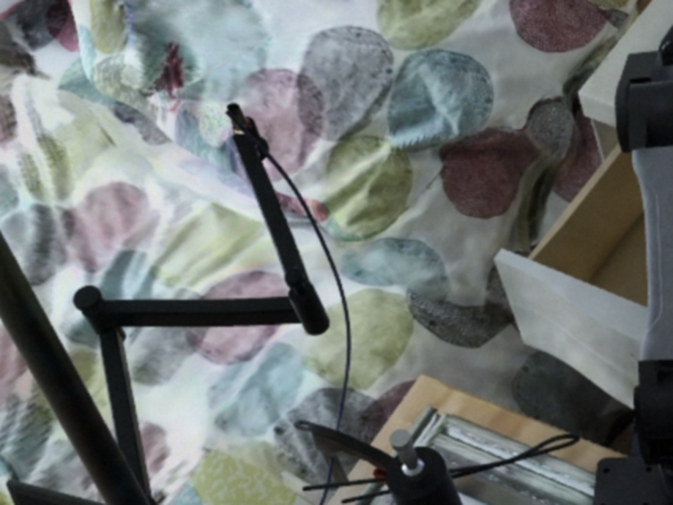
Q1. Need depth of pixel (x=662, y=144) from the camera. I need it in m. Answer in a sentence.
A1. Pixel (x=662, y=144) appears at a camera distance of 2.36 m.

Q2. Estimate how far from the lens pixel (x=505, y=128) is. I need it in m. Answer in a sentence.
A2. Judging by eye, pixel (x=505, y=128) is 3.01 m from the camera.

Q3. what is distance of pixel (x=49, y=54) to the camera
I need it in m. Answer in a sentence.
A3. From the viewpoint of this photo, pixel (x=49, y=54) is 3.46 m away.

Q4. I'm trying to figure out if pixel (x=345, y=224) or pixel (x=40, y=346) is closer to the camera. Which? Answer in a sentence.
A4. Of pixel (x=345, y=224) and pixel (x=40, y=346), the lower depth value goes to pixel (x=40, y=346).

